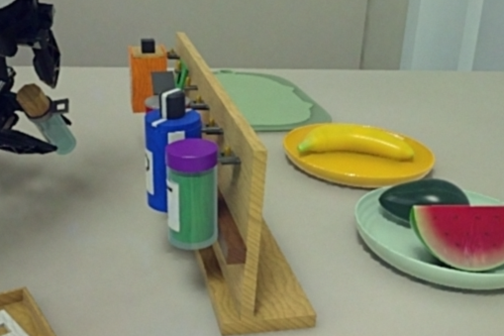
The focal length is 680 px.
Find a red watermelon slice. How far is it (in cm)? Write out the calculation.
Position in the image: (452, 230)
Opposite edges: (473, 206), (473, 270)
Size in the image = 270 − 206 = 64 px
Physical size ≈ 5.9 cm
Distance = focal length × physical size ÷ size in the image = 680 × 5.9 ÷ 64 = 62.7 cm
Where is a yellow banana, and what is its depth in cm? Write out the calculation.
Position in the image: (363, 137)
Opposite edges: (306, 136), (407, 144)
Size in the image = √((407 − 306)² + (144 − 136)²) = 101 px
Physical size ≈ 13.6 cm
Distance = focal length × physical size ÷ size in the image = 680 × 13.6 ÷ 101 = 91.6 cm
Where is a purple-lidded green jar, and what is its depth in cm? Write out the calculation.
Position in the image: (199, 197)
Opposite edges: (201, 139), (201, 248)
Size in the image = 248 − 139 = 109 px
Physical size ≈ 8.3 cm
Distance = focal length × physical size ÷ size in the image = 680 × 8.3 ÷ 109 = 51.8 cm
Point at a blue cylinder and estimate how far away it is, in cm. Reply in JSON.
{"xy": [164, 116], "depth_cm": 56.1}
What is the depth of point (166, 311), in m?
0.55
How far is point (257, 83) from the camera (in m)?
1.22
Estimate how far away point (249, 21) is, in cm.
161.1
